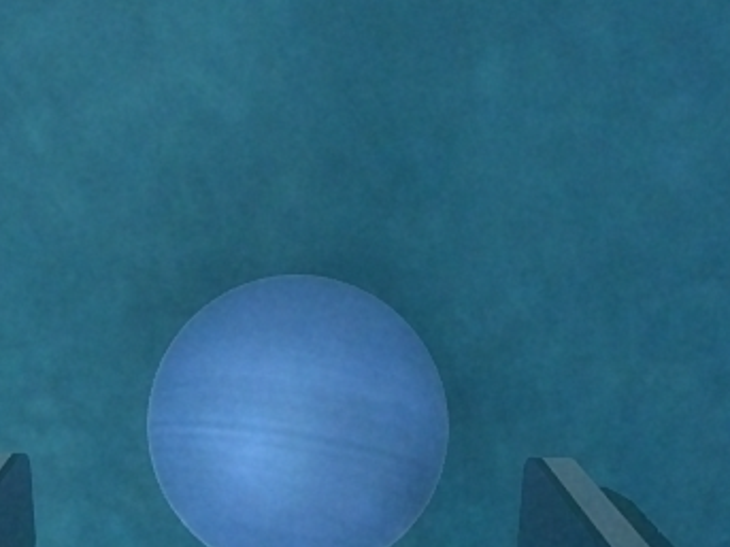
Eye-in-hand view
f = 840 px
> In gripper-forward terms, how far away is pixel [460, 67] from the tips?
Options: 5 cm | 10 cm | 3 cm
5 cm
> How far ahead of the fingertips, in the direction they point, is pixel [113, 305]?
Options: 12 cm | 25 cm | 6 cm | 51 cm
6 cm
> how far sideways is pixel [460, 67] from the tool tip
Options: 4 cm left | 4 cm right
4 cm right
> How far should the fingers shift up or down, in the wrist frame, to be in line with pixel [460, 67]?
Options: 8 cm up | 8 cm down
8 cm up
> How far vertically does pixel [113, 305] sit from the gripper's forward line, in the gripper's own frame?
Options: 2 cm down | 2 cm up
2 cm up
